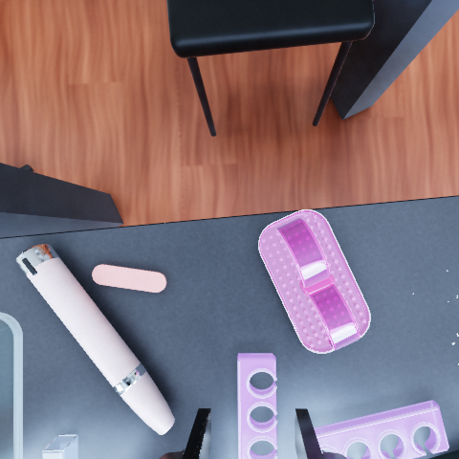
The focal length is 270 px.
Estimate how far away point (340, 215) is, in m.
0.18
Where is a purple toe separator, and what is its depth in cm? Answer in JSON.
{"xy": [267, 364], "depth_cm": 16.6}
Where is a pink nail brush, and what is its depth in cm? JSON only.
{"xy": [322, 270], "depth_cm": 13.5}
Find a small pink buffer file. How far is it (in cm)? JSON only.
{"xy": [129, 282], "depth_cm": 17.4}
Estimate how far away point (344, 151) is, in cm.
92.0
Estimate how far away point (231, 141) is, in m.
0.93
